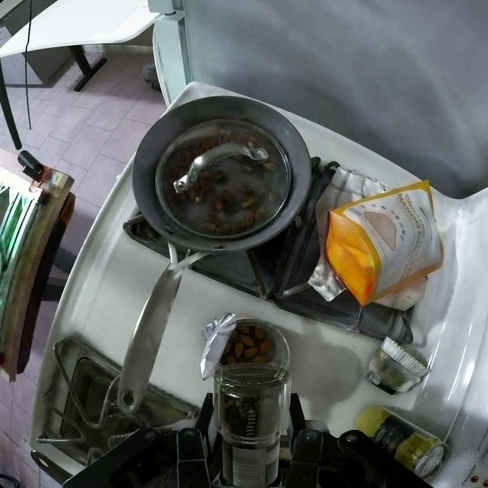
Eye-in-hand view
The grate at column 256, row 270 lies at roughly 28 cm from the camera.
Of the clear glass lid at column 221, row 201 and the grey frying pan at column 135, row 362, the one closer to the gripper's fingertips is the grey frying pan.
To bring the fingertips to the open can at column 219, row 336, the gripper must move 3 cm left, 1 cm up and 10 cm forward.
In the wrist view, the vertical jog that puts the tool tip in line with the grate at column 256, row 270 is 7 cm up.
